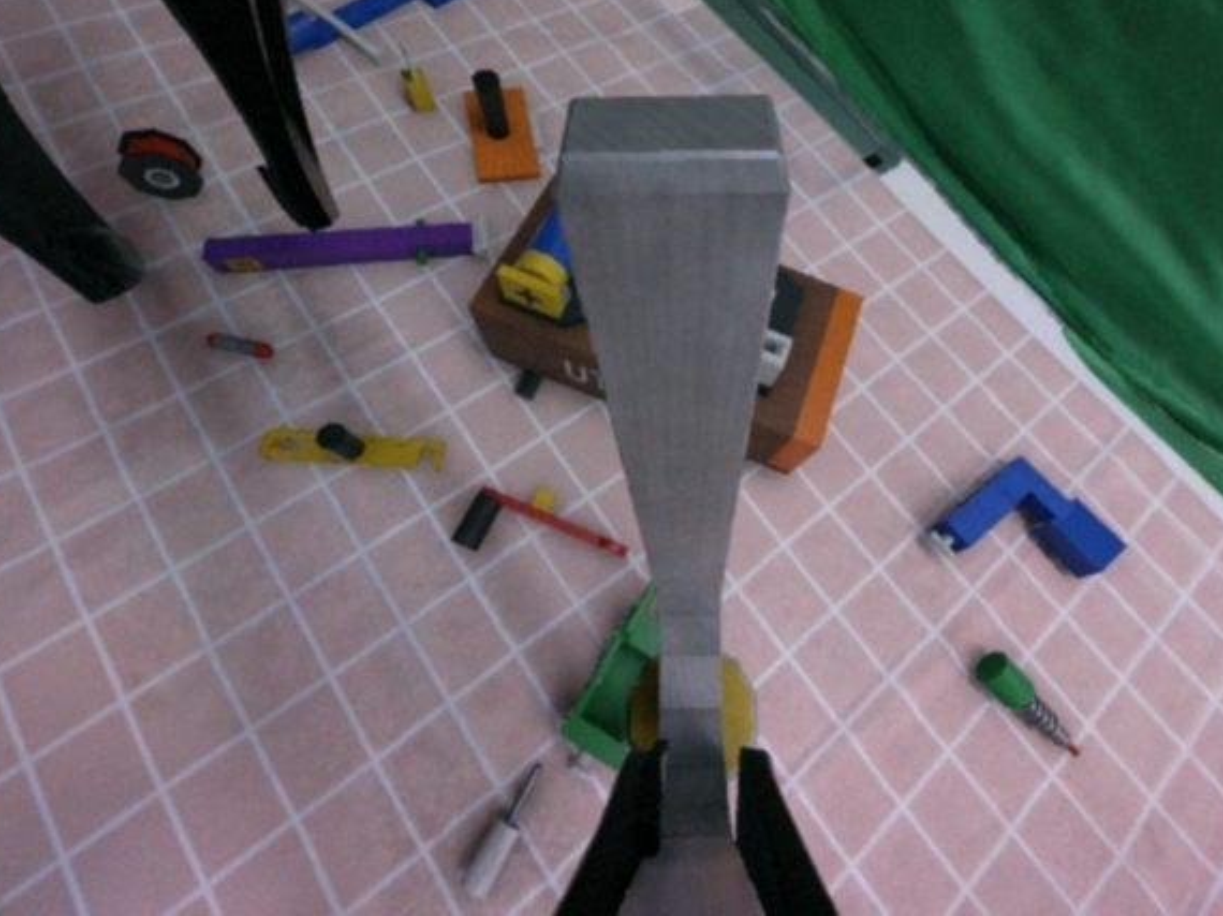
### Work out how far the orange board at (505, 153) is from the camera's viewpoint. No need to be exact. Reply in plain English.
Maybe 41 centimetres.

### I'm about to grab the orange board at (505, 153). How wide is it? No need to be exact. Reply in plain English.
Around 5 centimetres across.

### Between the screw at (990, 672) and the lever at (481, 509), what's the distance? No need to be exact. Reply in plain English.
Roughly 30 centimetres.

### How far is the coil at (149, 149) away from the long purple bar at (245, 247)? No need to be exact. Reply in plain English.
That's roughly 8 centimetres.

